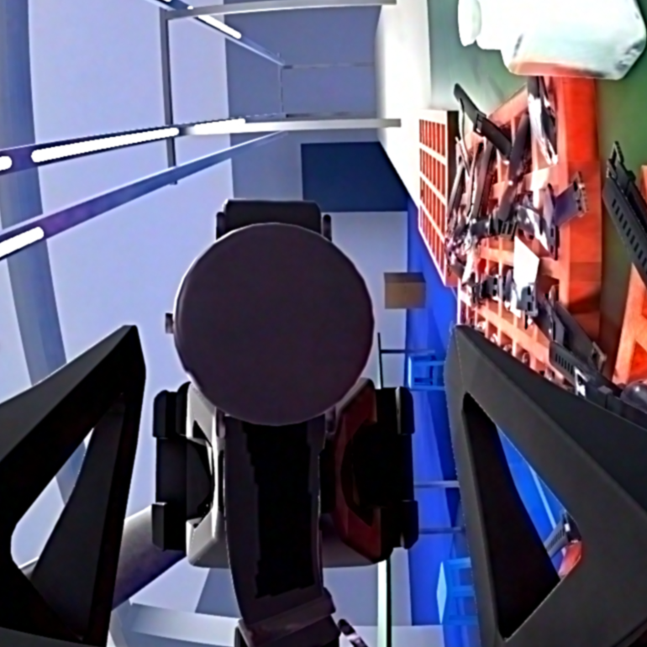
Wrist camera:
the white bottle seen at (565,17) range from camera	275 mm.
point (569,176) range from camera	384 mm.
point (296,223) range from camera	127 mm.
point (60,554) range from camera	89 mm.
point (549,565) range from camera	93 mm.
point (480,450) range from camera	104 mm.
